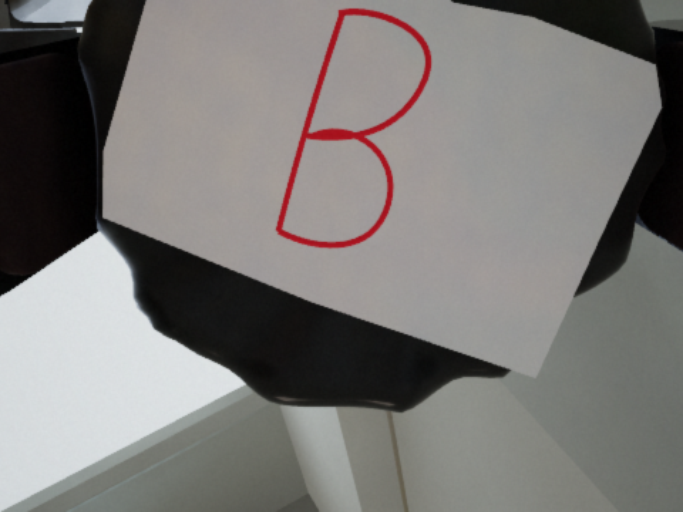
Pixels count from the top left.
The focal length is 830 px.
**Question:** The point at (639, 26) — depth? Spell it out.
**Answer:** One hundred nineteen millimetres.

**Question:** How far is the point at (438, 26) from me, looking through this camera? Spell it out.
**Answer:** One hundred seventeen millimetres.

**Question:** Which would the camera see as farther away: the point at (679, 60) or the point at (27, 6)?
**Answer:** The point at (27, 6).

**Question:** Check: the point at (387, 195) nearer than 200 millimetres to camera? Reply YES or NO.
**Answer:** YES.

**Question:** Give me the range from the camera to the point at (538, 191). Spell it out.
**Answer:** One hundred twenty-three millimetres.

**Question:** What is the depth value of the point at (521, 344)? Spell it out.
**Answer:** One hundred twenty-nine millimetres.

